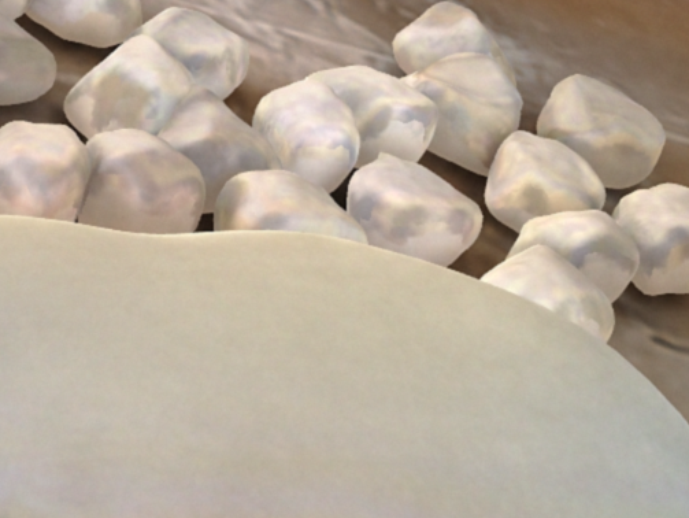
Give the depth of point (177,228) relative to the camera. Use cm. Return JSON.
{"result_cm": 41.5}
Give me the depth of point (195,400). Use cm. Return JSON.
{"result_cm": 27.7}
What distance separates point (195,400) from point (36,377), in cm? Return JSON.
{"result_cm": 2.0}
Who is nearer to the camera, point (437,23) or point (36,377)? Return JSON.
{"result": "point (36,377)"}
